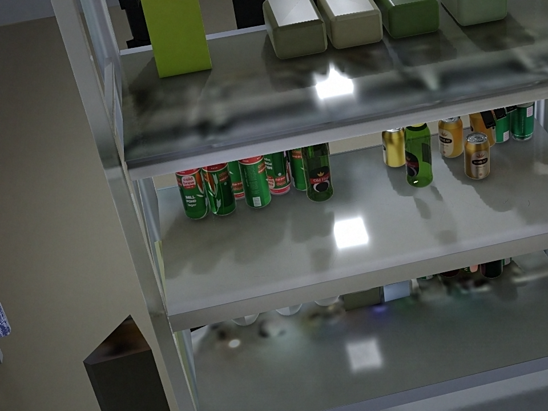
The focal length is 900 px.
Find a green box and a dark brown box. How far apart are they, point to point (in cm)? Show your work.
Green box: at (168, 27), depth ≈ 201.3 cm
Dark brown box: at (119, 382), depth ≈ 233.8 cm
Difference across the image ≈ 88.0 cm
Depth difference = 233.8 - 201.3 = 32.5 cm
Straight-line distance = √(difference across the image² + depth difference²) = √(88.0² + 32.5²) = 93.8 cm
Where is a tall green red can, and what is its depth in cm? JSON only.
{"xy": [194, 189], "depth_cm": 226.8}
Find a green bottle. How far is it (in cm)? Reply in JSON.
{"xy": [415, 161], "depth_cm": 230.6}
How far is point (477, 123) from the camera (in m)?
2.391
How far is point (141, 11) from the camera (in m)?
2.795
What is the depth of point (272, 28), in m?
2.066
